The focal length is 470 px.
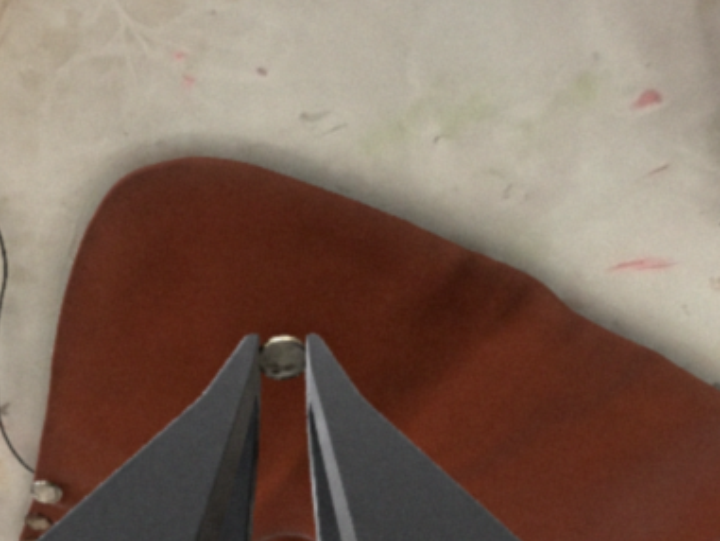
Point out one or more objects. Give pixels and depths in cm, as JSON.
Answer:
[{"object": "small round disc", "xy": [290, 356], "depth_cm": 11.3}]

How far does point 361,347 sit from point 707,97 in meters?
0.122

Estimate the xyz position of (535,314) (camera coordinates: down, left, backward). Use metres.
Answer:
(0.014, -0.055, -0.171)

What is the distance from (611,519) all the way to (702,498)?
3.8cm

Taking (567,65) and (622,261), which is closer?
(567,65)

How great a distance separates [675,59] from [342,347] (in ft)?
0.410

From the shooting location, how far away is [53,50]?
10.9cm

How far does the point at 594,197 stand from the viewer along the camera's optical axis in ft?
0.522

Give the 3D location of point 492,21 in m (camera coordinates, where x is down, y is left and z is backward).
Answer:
(-0.065, -0.032, -0.126)

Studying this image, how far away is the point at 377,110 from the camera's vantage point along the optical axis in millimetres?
133

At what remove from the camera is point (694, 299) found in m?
0.188

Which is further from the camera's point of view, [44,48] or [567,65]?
[567,65]

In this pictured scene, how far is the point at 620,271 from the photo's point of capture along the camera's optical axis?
6.95 inches

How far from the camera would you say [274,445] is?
193 millimetres

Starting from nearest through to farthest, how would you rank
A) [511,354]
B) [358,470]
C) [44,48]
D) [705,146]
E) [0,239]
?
1. [358,470]
2. [44,48]
3. [0,239]
4. [705,146]
5. [511,354]

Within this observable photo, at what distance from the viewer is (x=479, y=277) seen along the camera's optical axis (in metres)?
0.159

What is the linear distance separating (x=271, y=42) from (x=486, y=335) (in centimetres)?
12.1

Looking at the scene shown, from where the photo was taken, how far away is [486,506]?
0.227 m
